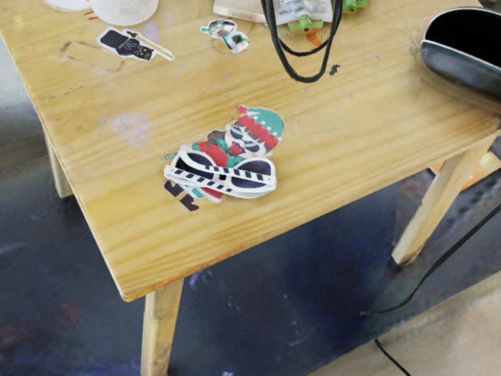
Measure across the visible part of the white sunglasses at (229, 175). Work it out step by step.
Actual size ≈ 12.3 cm
Edge pixels: (165, 168), (276, 180)
Size in pixels = √((276 − 165)² + (180 − 168)²) = 112 px
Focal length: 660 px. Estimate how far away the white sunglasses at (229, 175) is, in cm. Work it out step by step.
Depth = focal length × actual size / size in pixels = 660 × 12.3 / 112 = 72.5 cm
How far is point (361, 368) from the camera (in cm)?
159.1
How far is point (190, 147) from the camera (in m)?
0.747
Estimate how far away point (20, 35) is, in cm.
80.6
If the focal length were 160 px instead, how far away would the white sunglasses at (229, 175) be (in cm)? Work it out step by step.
Depth = focal length × actual size / size in pixels = 160 × 12.3 / 112 = 17.6 cm
